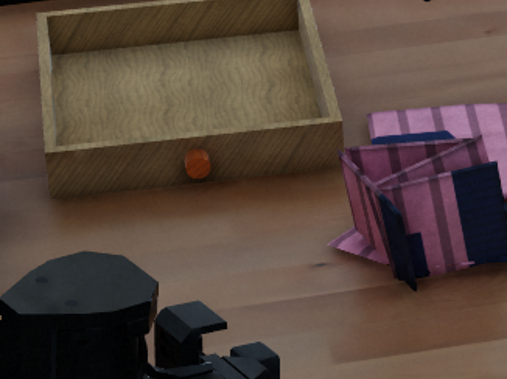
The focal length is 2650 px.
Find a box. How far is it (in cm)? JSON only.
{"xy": [251, 67], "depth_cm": 209.7}
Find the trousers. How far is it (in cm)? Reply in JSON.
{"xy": [411, 179], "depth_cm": 178.9}
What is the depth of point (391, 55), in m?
2.12
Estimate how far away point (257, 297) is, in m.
1.80
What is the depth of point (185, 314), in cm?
141.0
